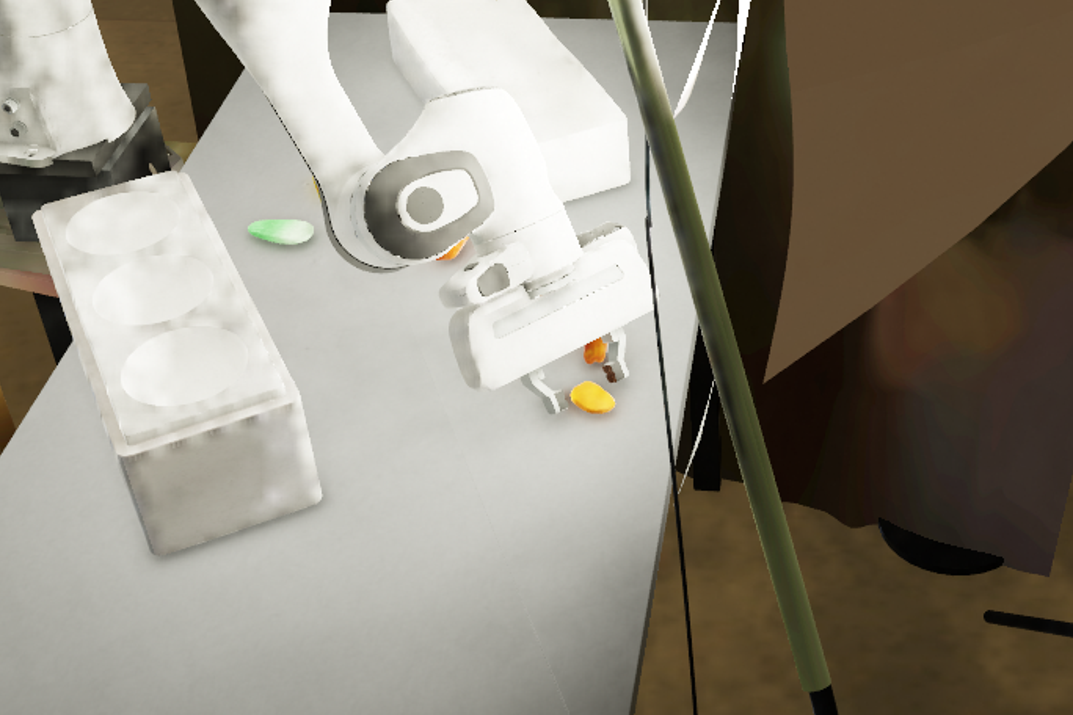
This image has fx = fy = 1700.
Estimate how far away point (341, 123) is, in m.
1.530
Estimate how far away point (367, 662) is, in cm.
131.9
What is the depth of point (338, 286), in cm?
171.2
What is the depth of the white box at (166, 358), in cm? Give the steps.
Physical size ≈ 15.0 cm
Edge pixels: (89, 386), (263, 324)
Size in the image = sqrt((263 - 89)^2 + (386 - 324)^2) = 185 px
Depth = focal length * physical size / size in the image = 1700 * 15.0 / 185 = 137.8 cm
